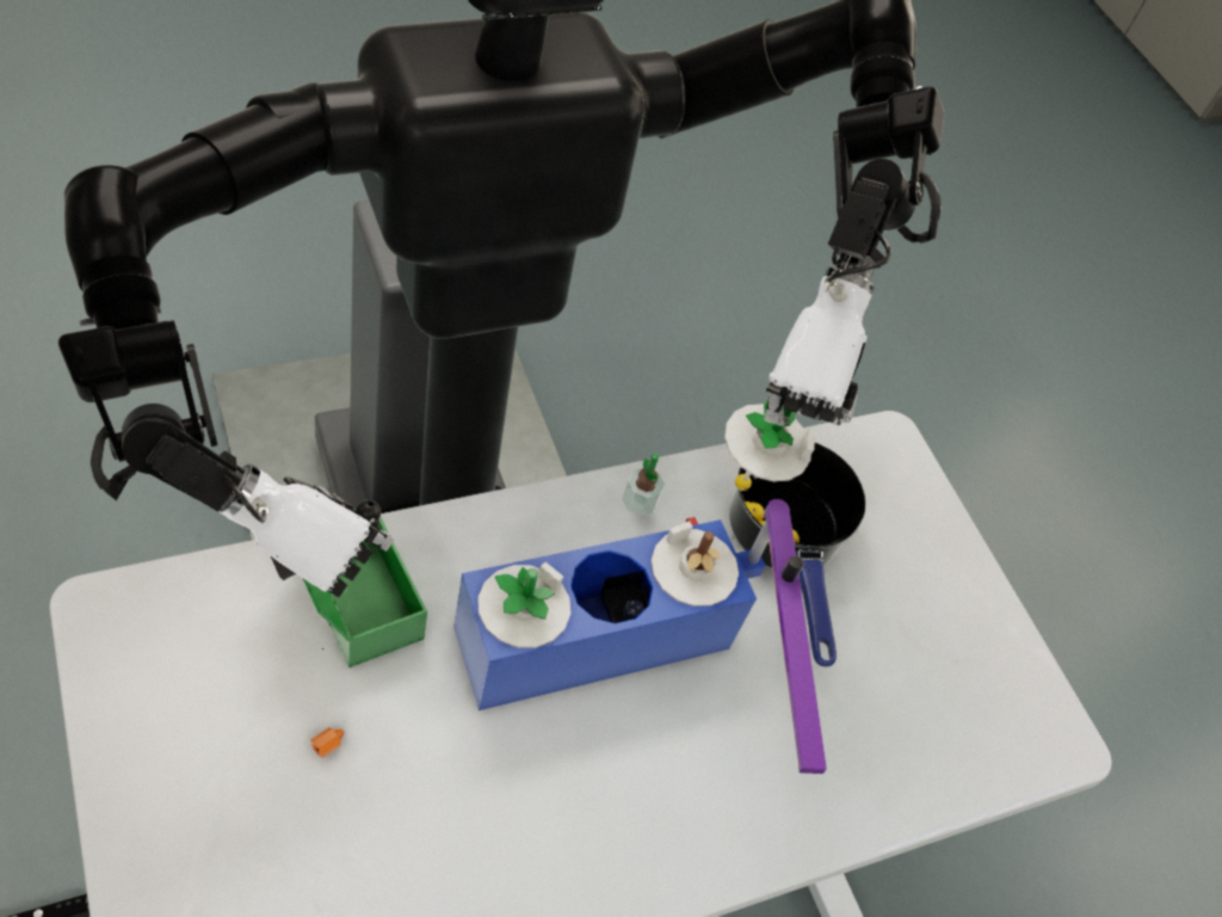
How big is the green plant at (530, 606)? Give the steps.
Actual size ≈ 10.4 cm
Edges: (478, 610), (570, 603)
Size in the image = √((570 - 478)² + (610 - 603)²) = 92 px
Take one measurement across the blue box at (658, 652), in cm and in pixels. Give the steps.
Actual size ≈ 39.3 cm
Edges: (467, 674), (807, 635)
Size in the image = √((807 - 467)² + (674 - 635)²) = 342 px
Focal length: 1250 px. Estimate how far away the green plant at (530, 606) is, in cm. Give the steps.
Depth = focal length × actual size / size in the image = 1250 × 10.4 / 92 = 141.3 cm
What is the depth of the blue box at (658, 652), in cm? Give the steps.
Depth = focal length × actual size / size in the image = 1250 × 39.3 / 342 = 143.6 cm
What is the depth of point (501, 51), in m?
1.34
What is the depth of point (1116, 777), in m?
2.41
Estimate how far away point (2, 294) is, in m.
2.62
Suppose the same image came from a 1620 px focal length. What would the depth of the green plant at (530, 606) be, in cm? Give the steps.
Depth = focal length × actual size / size in the image = 1620 × 10.4 / 92 = 183.1 cm
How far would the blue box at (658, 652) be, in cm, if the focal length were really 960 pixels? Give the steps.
Depth = focal length × actual size / size in the image = 960 × 39.3 / 342 = 110.3 cm
